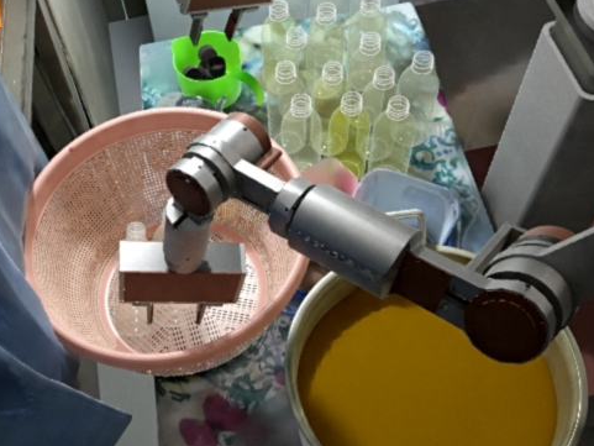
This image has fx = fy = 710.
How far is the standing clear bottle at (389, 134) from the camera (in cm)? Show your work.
Physical size: about 6.0 cm
Endpoints: (373, 132), (413, 138)
Size in the image = sqrt((413 - 373)^2 + (138 - 132)^2) = 40 px
Depth = focal length * physical size / size in the image = 710 * 6.0 / 40 = 106.5 cm
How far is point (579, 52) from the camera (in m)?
0.872
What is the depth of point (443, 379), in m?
0.876
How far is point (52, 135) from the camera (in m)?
1.439
